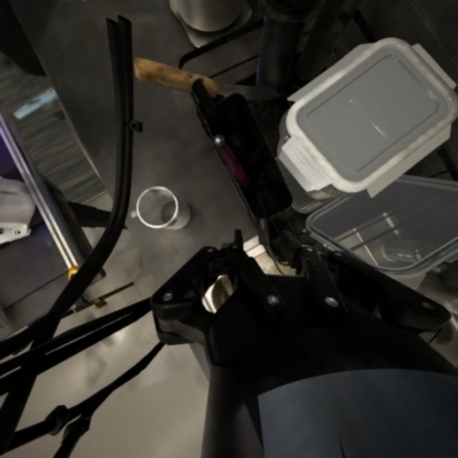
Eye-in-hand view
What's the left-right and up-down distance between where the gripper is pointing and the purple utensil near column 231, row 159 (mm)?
To line the gripper up with the purple utensil near column 231, row 159, it should move 32 millimetres left and 78 millimetres up.
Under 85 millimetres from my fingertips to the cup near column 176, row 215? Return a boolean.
False
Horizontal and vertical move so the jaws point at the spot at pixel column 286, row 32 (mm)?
Aligning the claw with the spot at pixel column 286, row 32 in the gripper's frame takes 46 millimetres right and 250 millimetres up.
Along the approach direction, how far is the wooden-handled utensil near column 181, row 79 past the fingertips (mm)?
The forward offset of the wooden-handled utensil near column 181, row 79 from the gripper's fingertips along the gripper's axis is 136 millimetres.
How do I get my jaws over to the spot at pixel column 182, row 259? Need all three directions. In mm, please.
In gripper coordinates, the offset from the fingertips to the spot at pixel column 182, row 259 is 143 millimetres left, 128 millimetres down and 146 millimetres forward.
